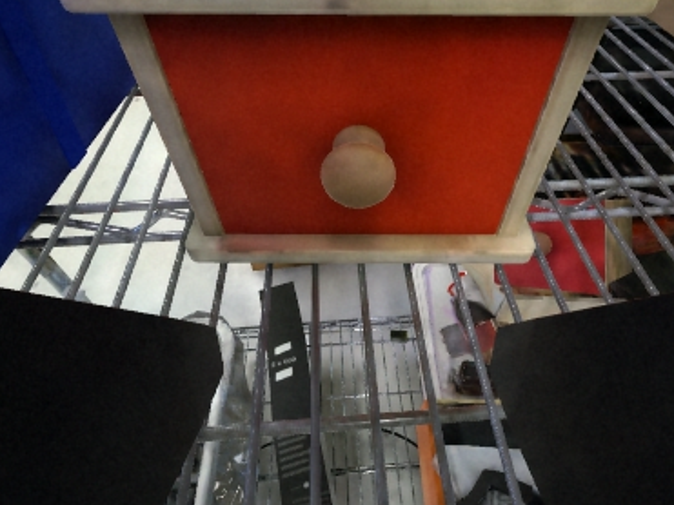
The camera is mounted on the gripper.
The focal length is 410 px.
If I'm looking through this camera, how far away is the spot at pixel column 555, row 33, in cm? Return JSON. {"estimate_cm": 10.9}
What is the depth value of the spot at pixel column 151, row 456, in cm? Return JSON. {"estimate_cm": 6.0}
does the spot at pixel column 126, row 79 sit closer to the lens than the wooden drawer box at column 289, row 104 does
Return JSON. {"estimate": false}
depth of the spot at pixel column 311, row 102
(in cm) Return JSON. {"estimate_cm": 13.0}
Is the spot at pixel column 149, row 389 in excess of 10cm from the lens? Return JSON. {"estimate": false}
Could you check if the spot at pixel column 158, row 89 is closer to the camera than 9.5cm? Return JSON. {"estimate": false}
